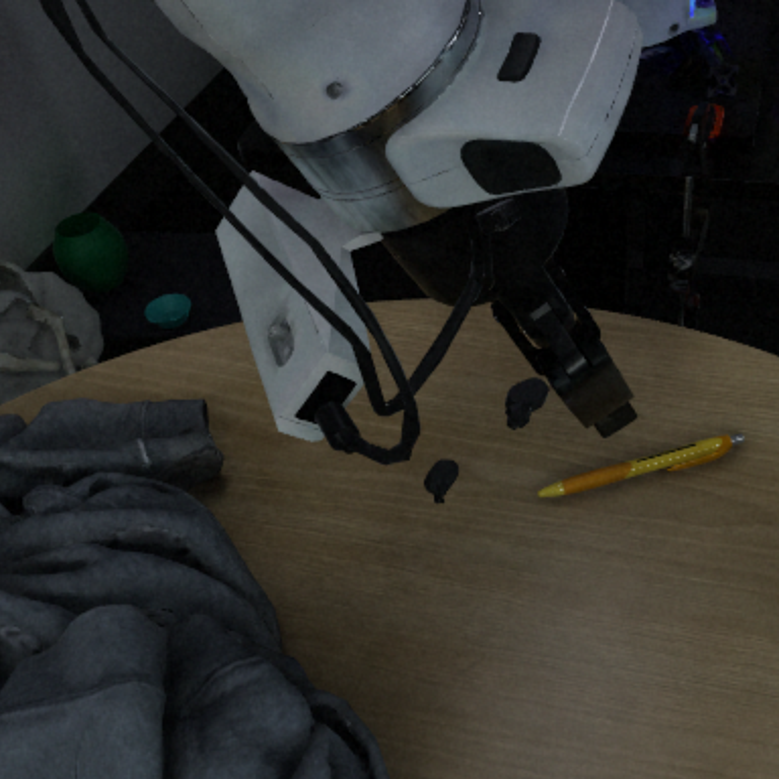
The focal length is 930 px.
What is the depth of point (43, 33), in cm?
190.2
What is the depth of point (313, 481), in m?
0.60
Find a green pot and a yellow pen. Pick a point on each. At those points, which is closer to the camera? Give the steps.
Green pot: at (80, 256), depth ≈ 194.5 cm
Yellow pen: at (625, 469), depth ≈ 57.6 cm
Depths: 57.6 < 194.5
Answer: yellow pen
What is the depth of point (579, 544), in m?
0.55
